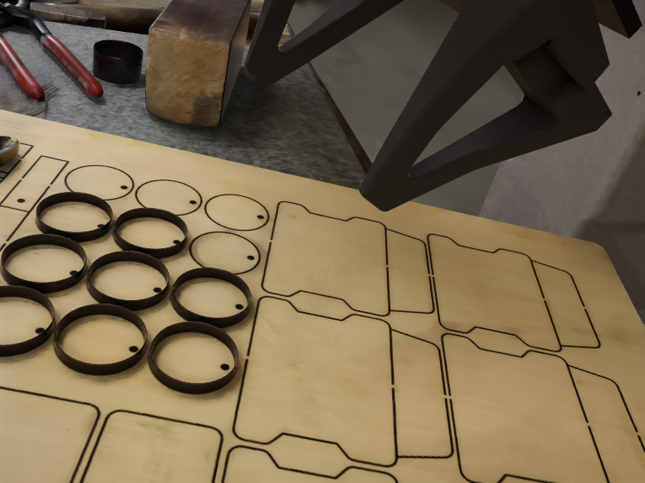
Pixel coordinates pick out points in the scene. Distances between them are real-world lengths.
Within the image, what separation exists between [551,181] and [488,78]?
1.857 ft

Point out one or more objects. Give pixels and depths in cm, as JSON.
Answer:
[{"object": "brown wooden block", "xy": [202, 64], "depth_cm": 54.7}, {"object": "black ring", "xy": [110, 67], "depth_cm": 60.6}]

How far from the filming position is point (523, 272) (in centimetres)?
47.8

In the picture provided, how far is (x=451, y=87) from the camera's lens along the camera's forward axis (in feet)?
0.644

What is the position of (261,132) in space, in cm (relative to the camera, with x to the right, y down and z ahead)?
(-5.3, -9.5, 60.3)

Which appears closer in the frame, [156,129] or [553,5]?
[553,5]

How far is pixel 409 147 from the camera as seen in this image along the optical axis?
0.211 metres

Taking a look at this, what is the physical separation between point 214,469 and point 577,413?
0.653 feet

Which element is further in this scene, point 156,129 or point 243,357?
point 156,129

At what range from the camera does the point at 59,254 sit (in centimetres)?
38.5

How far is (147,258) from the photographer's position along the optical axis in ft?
1.287

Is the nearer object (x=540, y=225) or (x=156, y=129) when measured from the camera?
(x=156, y=129)

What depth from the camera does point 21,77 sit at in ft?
1.833

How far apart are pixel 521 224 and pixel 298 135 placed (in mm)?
300

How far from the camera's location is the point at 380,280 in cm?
43.3

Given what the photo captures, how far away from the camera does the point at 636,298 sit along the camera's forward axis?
776 mm

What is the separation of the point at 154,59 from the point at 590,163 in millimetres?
417

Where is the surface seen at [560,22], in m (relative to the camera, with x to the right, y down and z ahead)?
(0.063, -0.059, 0.185)
